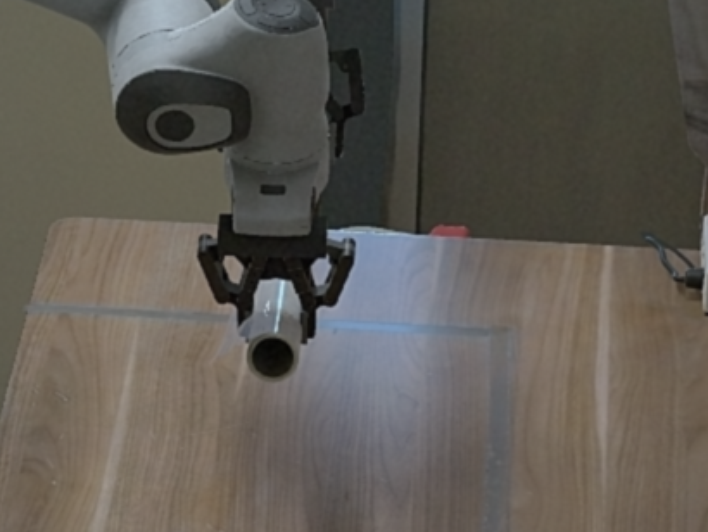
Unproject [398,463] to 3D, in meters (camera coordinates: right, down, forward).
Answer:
(0.041, 0.183, 4.679)

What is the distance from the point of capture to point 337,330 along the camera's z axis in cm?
493.2

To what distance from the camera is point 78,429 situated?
15.498 feet

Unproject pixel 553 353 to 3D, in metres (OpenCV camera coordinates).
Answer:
(0.193, 0.084, 4.901)

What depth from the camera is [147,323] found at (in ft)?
16.186

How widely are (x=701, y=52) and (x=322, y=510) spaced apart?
0.773 meters

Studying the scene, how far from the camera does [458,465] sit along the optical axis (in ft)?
15.353

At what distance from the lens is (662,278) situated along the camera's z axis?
5062 millimetres

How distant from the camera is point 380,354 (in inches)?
192.36

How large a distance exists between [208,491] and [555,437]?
1.132 ft

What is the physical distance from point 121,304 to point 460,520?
1.779 ft

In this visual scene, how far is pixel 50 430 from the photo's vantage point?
4719 mm

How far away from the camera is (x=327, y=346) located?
4900 millimetres

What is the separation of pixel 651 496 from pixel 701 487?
0.051 meters

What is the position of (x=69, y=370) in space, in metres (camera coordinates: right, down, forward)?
(-0.271, 0.100, 4.835)

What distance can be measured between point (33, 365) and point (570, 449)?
1.737 feet

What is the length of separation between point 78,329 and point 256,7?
33.56 inches

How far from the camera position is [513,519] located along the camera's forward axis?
15.048ft
